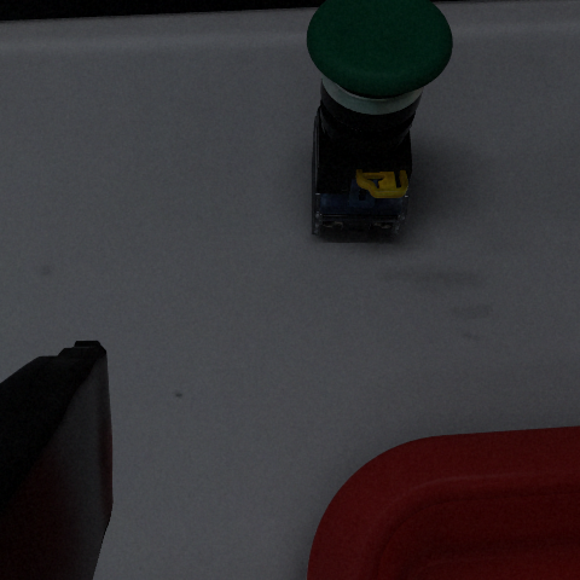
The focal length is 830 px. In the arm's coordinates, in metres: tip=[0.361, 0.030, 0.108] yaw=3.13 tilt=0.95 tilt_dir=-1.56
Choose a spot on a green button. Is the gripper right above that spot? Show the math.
Green button: at (347, 161)
Where the gripper would land: (339, 562)
Error right in the picture ≈ 0.008 m
Error up in the picture ≈ 0.110 m
Picture right, in the arm's axes = (cos(yaw), sin(yaw)) = (cos(3.13), sin(3.13)) = (-1.000, 0.012)
Picture up, in the arm's axes = (-sin(yaw), cos(yaw)) = (-0.012, -1.000)
Move = error right × picture right + error up × picture up = 0.008 × (-1.000, 0.012) + 0.110 × (-0.012, -1.000) = (-0.009, -0.110) m
Goal = tip + move = (0.361, 0.030) + (-0.009, -0.110) = (0.352, -0.080) m
Distance to move = √((-0.009)² + (-0.110)²) = 0.110 m
Lined up (within 0.02 m)? 0.110 ≥ 0.02, so no
